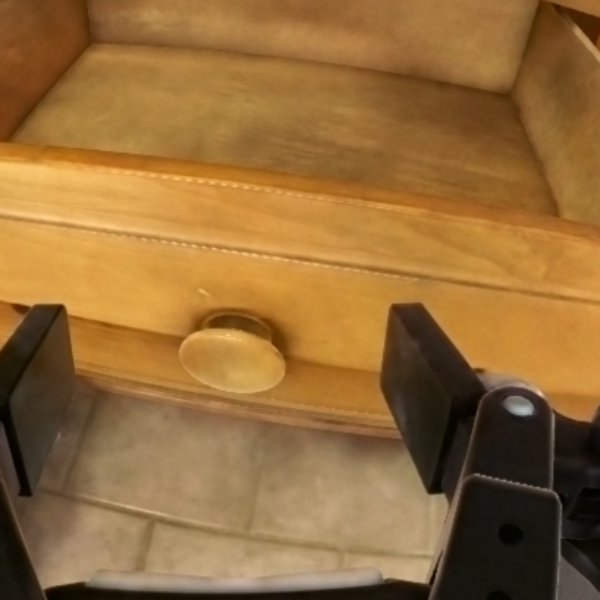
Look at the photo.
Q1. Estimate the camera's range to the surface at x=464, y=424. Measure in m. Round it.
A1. 0.08

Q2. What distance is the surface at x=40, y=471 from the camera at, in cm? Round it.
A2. 9

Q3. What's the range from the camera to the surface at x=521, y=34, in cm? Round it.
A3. 48

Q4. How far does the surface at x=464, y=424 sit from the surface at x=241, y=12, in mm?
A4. 523

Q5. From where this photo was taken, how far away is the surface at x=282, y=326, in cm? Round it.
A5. 23

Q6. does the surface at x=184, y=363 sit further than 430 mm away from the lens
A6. no

